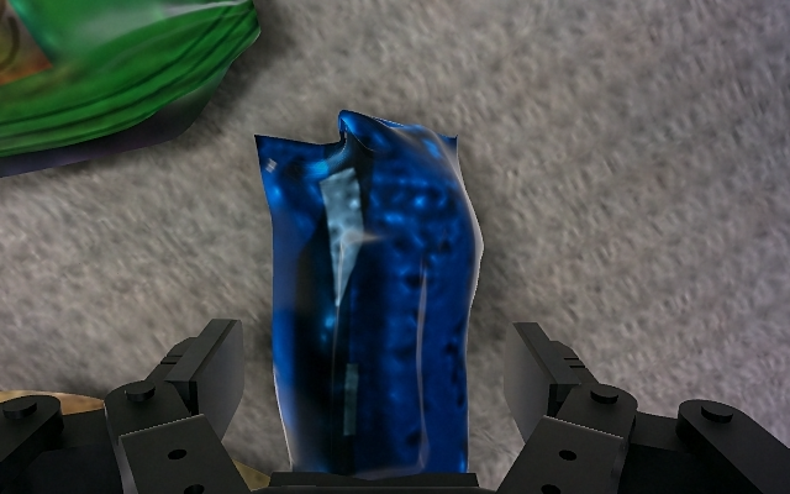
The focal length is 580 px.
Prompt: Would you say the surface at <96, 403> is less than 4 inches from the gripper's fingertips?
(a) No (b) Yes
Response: (b)

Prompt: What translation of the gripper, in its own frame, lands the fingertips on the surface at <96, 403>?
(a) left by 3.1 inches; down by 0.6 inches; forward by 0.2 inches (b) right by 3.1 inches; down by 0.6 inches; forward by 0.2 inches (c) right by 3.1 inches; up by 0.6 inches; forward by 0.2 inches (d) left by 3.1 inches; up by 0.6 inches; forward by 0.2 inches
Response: (a)

